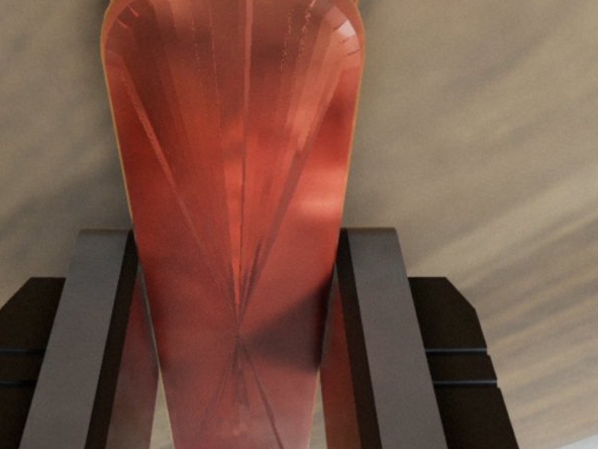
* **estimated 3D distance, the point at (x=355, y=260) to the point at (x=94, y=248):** 2.6 cm
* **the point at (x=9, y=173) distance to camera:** 11.0 cm
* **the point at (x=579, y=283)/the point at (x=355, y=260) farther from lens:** The point at (x=579, y=283)
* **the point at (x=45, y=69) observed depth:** 9.6 cm
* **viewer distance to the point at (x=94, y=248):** 8.7 cm
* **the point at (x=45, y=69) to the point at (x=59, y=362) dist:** 3.7 cm
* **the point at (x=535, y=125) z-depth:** 10.7 cm
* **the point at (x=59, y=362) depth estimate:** 7.4 cm
